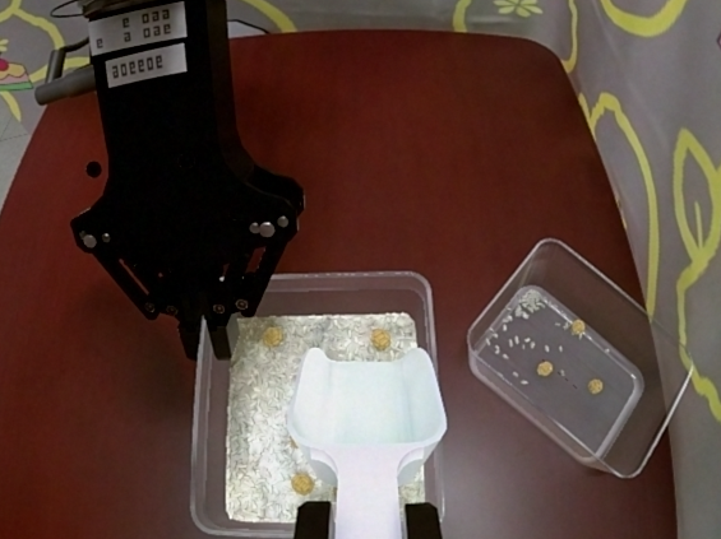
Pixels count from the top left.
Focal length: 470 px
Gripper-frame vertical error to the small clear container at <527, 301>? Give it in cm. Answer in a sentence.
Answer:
Move the gripper 6.0 cm down.
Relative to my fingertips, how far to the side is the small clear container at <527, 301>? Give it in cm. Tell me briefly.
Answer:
Roughly 12.0 cm right.
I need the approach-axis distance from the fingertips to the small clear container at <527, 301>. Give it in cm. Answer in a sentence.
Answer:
That'd be 21.7 cm.
